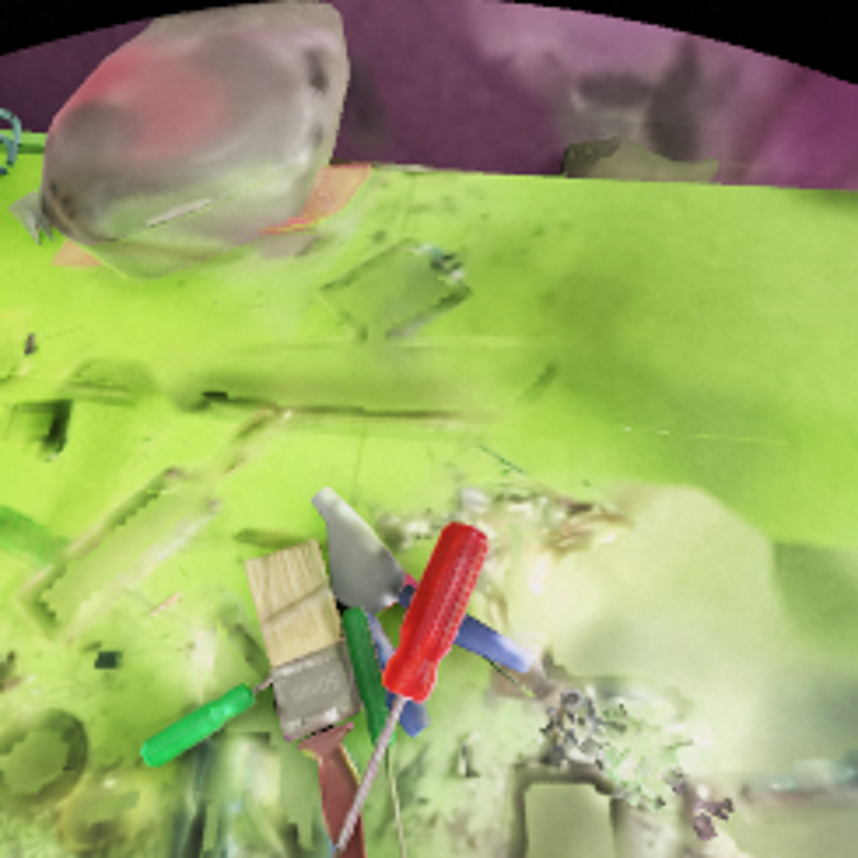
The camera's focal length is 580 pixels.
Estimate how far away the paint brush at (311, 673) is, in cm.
34.0
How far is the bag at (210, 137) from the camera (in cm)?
48.4
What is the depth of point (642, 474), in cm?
43.4
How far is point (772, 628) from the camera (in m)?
0.38
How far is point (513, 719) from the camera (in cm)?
36.3
